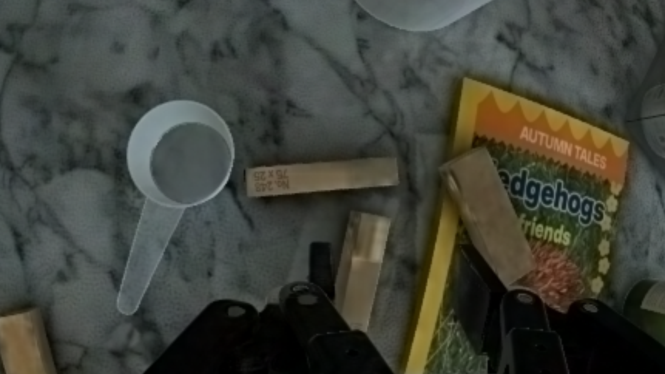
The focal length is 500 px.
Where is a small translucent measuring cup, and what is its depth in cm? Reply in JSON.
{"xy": [161, 153], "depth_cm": 25.0}
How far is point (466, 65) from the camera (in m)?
0.265
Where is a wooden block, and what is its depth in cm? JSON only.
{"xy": [283, 184], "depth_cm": 23.5}
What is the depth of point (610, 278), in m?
0.289
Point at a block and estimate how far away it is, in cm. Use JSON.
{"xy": [27, 360], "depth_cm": 23.9}
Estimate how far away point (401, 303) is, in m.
0.274
